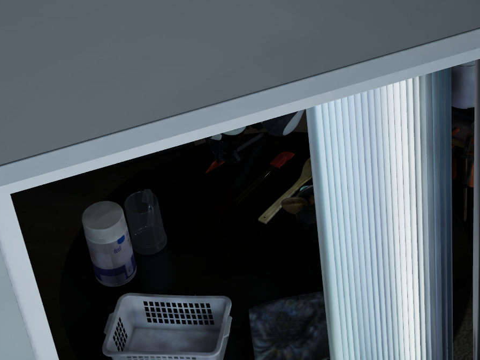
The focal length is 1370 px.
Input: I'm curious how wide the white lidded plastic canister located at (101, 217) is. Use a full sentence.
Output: From the image, the width of the white lidded plastic canister located at (101, 217) is estimated at 0.1 meters.
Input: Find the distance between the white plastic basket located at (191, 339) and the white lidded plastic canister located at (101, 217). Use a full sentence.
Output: From the white plastic basket located at (191, 339) to the white lidded plastic canister located at (101, 217) it is 0.4 meters.
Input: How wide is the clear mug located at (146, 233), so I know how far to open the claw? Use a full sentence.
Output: Measured across, the clear mug located at (146, 233) comes to 0.1 meters.
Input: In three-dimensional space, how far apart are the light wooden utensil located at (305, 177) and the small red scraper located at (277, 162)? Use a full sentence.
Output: The small red scraper located at (277, 162) lies at a distance from the light wooden utensil located at (305, 177) of about 0.1 meters.
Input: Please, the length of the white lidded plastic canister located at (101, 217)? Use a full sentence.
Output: The length of the white lidded plastic canister located at (101, 217) is about 0.2 meters.
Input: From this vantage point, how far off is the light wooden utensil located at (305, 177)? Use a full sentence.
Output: The camera is separated from the light wooden utensil located at (305, 177) by 3.7 meters.
